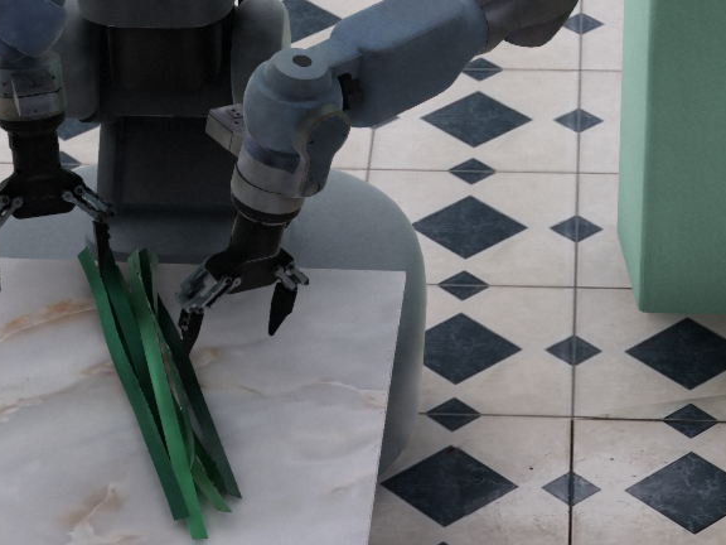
Does the long green strip seen at column 140, row 413 appear deeper in the image than the spot at column 100, row 170? (Y/N)
N
Does the spot at column 221, row 105 appear deeper in the image than the spot at column 679, row 245? (Y/N)
N
Does the spot at column 121, row 162 appear deeper in the image than the dark green strip seen at column 173, row 374? (Y/N)
Y
Does the spot at column 416, row 401 appear deeper in the image than the spot at column 209, row 415? (Y/N)
Y
What's the depth of the spot at column 663, row 281 in this frame in feet? A rough figure will do. Tell me briefly.
Depth: 13 ft.
